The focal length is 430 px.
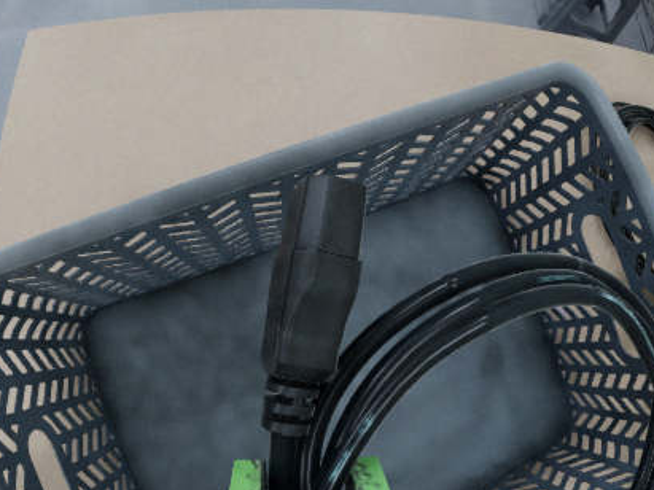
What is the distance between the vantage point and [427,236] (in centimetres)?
27.3

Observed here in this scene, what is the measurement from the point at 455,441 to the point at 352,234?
21.5 centimetres

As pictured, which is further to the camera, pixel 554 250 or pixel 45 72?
pixel 45 72

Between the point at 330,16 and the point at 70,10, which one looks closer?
the point at 330,16

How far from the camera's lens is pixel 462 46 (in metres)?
0.314

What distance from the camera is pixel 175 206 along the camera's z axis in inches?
5.36

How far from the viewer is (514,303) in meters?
0.105

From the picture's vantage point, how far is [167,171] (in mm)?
269

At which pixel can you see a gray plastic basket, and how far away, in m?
(201, 400), 0.239 m

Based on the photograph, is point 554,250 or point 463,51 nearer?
point 554,250

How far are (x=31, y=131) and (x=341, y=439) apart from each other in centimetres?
31.1

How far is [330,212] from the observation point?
0.097 metres

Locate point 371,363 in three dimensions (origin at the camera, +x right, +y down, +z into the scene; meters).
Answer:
(0.028, 0.072, 0.255)

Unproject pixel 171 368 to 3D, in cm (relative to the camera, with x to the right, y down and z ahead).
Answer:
(-9.2, 7.7, 24.0)

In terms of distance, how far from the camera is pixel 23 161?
25.8cm

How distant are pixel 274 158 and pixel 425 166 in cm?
10.3

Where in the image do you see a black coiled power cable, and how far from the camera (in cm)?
(307,296), 9.3 cm

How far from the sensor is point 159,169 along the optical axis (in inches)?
10.59

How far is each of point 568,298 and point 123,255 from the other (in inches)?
6.32
